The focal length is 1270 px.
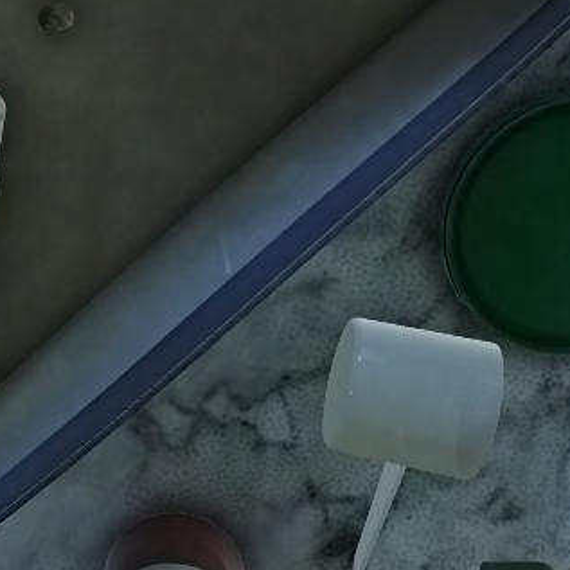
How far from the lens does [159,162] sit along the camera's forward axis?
1.333 feet

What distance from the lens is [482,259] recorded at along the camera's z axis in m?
0.419

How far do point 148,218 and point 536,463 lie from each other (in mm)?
162

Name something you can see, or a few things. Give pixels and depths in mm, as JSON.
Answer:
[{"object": "white plastic scoop", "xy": [432, 428], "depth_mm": 395}]

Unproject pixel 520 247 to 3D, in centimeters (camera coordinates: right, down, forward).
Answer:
(7.6, -1.2, 41.9)

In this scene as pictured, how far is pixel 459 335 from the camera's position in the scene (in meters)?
0.434

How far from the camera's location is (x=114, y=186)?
1.337 feet

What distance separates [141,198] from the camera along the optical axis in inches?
16.12

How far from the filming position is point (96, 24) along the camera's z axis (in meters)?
0.392

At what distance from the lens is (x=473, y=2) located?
14.28 inches

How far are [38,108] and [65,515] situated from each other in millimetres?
146

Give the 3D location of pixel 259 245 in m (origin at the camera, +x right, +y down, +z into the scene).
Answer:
(-0.007, -0.010, 0.329)

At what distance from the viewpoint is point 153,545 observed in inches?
16.67
